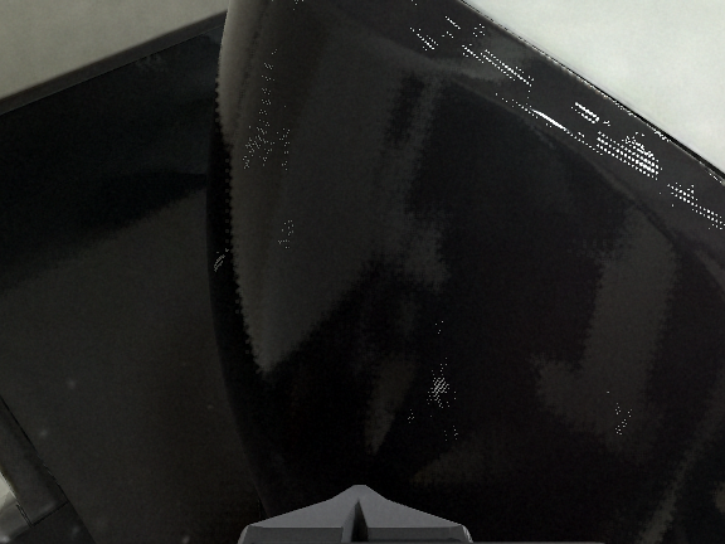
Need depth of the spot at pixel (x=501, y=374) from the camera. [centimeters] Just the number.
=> 17.4
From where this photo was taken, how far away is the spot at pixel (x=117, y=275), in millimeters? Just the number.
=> 537
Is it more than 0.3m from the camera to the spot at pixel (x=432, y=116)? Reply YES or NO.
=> NO.
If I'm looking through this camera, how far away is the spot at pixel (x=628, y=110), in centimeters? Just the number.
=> 15.5
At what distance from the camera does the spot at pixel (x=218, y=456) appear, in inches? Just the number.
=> 17.2
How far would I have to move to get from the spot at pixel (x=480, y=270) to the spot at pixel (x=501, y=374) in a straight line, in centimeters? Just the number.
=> 2.8
